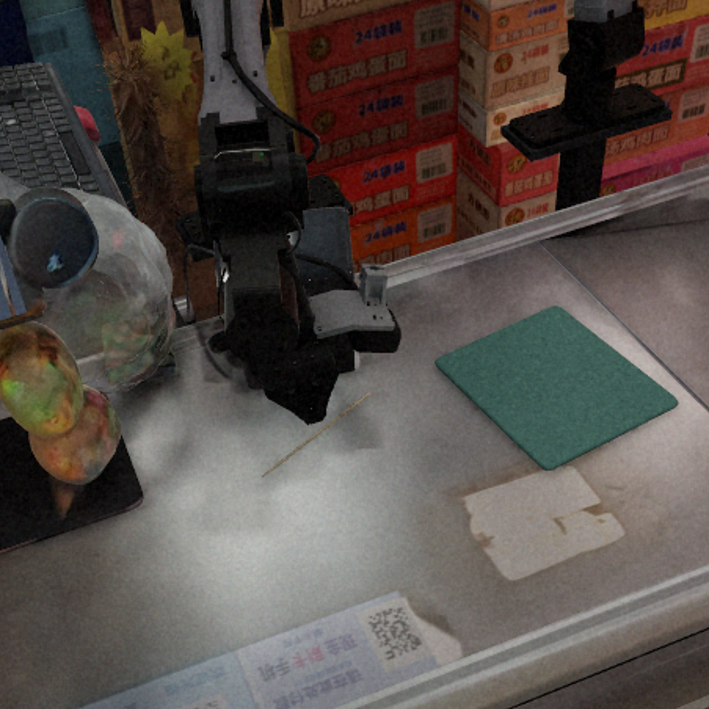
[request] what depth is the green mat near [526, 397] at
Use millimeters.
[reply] 1027
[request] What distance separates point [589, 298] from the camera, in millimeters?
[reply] 1145
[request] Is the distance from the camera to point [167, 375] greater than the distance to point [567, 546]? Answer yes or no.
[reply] Yes
